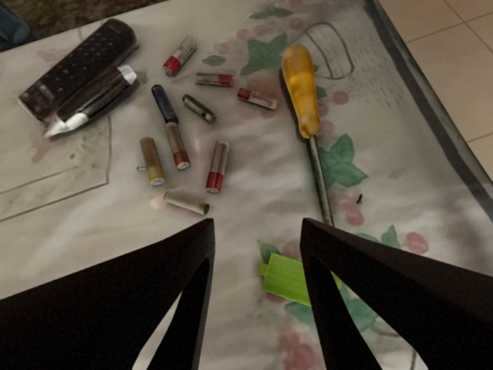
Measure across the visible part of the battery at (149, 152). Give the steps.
Physical span ≈ 5.2 cm
Edges: (145, 136), (158, 184)
Span in the image = √((158 − 145)² + (184 − 136)²) = 50 px
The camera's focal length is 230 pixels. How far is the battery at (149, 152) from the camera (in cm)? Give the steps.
Distance = focal length × physical span ÷ span in the image = 230 × 5.2 ÷ 50 = 23.9 cm
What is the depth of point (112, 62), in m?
0.275
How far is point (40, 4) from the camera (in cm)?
34.4
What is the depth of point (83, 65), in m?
0.262
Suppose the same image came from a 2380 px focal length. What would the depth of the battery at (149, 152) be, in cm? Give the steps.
Distance = focal length × physical span ÷ span in the image = 2380 × 5.2 ÷ 50 = 247.5 cm
